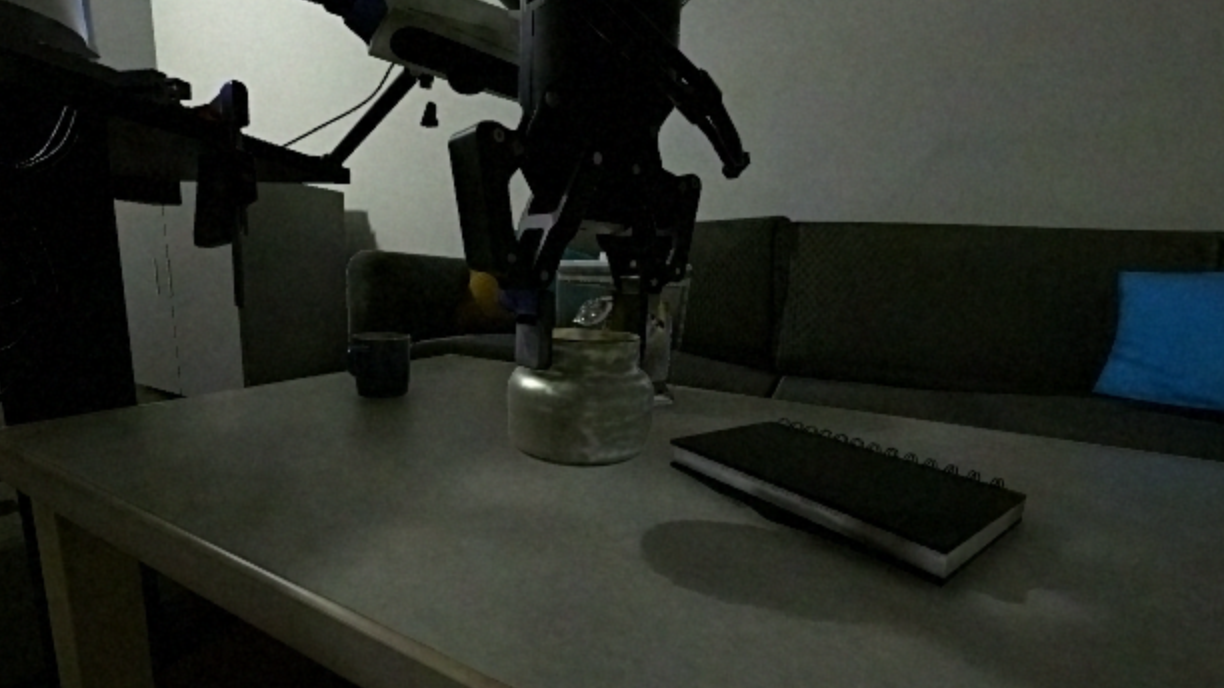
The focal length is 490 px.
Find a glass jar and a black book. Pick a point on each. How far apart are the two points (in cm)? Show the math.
Glass jar: at (583, 395), depth ≈ 22.6 cm
Black book: at (777, 461), depth ≈ 34.0 cm
Difference in the image plane ≈ 14.6 cm
Depth difference = 34.0 − 22.6 = 11.4 cm
Distance = √(difference in the image plane² + depth difference²) = √(14.6² + 11.4²) = 18.5 cm
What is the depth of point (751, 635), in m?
0.20
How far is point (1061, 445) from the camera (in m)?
0.49
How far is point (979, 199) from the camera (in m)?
1.19
